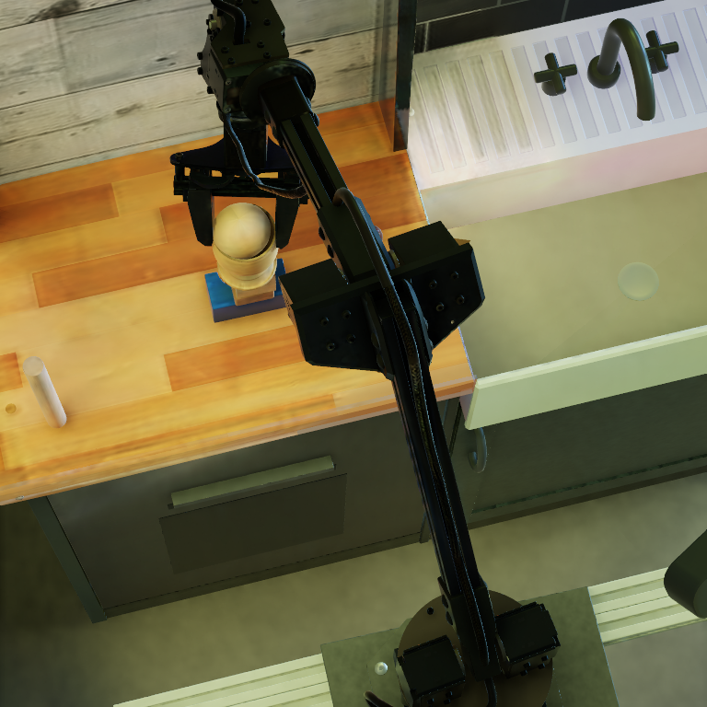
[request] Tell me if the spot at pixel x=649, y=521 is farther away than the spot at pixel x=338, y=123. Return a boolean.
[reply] true
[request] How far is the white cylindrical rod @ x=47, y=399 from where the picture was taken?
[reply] 1.4 m, roughly.
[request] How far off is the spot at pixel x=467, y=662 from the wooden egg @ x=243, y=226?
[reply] That's roughly 0.3 m.
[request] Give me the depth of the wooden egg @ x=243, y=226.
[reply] Somewhere near 1.4 m.
